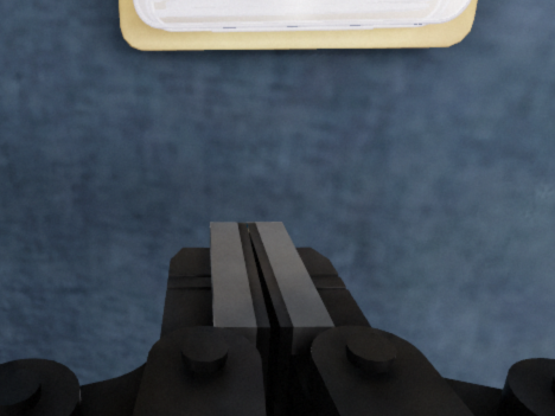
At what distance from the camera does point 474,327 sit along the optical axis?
23.1 centimetres

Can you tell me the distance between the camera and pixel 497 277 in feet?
0.73

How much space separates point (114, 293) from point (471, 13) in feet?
0.58

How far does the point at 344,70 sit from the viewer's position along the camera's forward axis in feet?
0.62

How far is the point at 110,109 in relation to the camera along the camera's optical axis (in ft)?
0.62

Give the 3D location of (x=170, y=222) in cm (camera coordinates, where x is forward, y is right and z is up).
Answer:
(20.8, -4.9, -0.6)

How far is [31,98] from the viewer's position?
0.612 ft

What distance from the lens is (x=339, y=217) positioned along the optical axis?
211 mm

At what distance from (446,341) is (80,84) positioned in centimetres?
19.5

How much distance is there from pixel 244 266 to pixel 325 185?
0.445 ft

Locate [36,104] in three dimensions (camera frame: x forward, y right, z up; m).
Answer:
(0.188, -0.102, 0.043)

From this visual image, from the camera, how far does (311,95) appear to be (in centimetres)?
19.3

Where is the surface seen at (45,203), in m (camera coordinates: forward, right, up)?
(0.202, -0.105, 0.002)

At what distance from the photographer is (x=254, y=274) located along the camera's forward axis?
0.232 feet

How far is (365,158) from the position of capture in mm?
202
